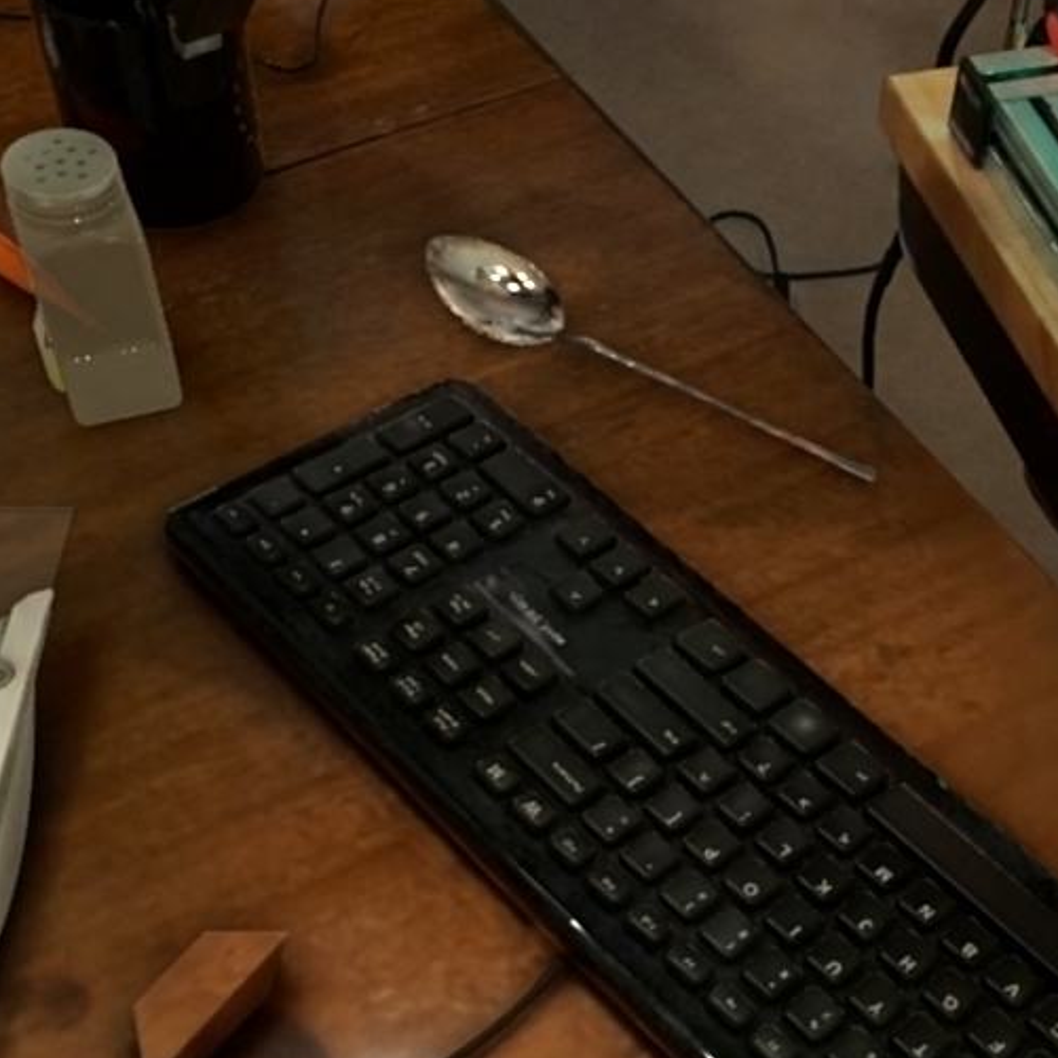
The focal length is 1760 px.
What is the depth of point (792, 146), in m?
2.097
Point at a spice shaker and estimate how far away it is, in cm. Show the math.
Position in the image: (98, 292)
Opposite edges: (38, 308), (154, 280)
Size in pixels = √((154 - 38)² + (308 - 280)²) = 119 px
Real size ≈ 4.2 cm
Distance from the camera = focal length · real size / size in pixels = 1760 · 4.2 / 119 = 62.1 cm
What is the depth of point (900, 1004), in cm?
54.4
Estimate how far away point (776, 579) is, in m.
0.669
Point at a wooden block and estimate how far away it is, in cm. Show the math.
Position in the image: (184, 999)
Opposite edges: (173, 964), (236, 1027)
Size in pixels = √((236 - 173)² + (1027 - 964)²) = 89 px
Real size ≈ 2.8 cm
Distance from the camera = focal length · real size / size in pixels = 1760 · 2.8 / 89 = 55.4 cm
